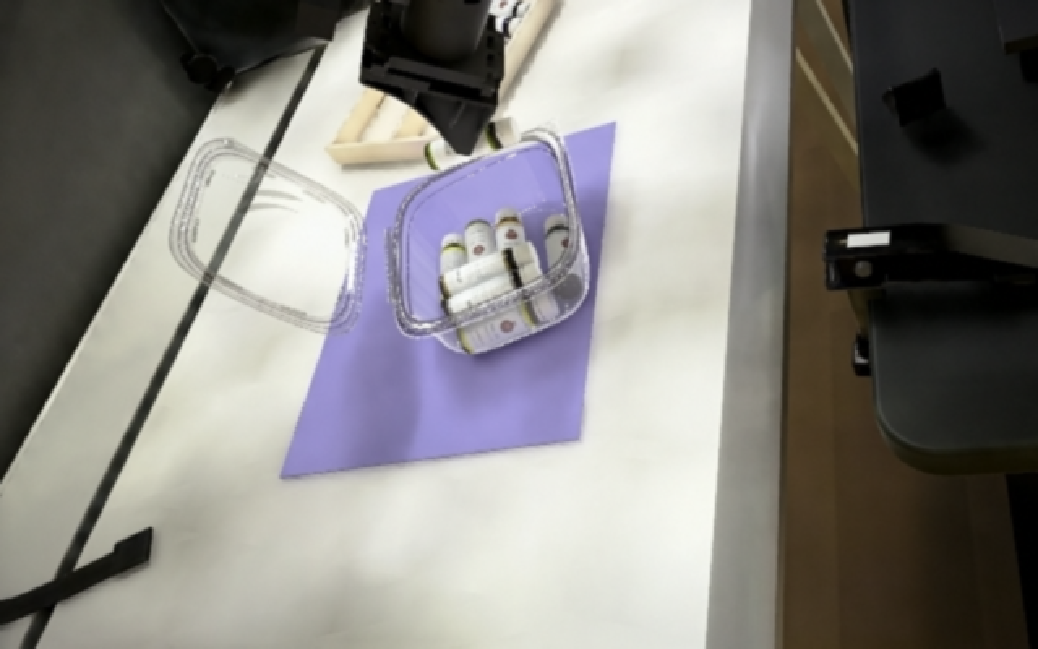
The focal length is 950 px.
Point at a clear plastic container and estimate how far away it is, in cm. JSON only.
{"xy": [226, 226], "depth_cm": 69.3}
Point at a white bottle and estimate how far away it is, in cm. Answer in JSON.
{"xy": [437, 156], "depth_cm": 76.8}
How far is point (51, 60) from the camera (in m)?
1.074
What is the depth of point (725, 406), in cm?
60.4
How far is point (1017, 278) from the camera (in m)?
0.491
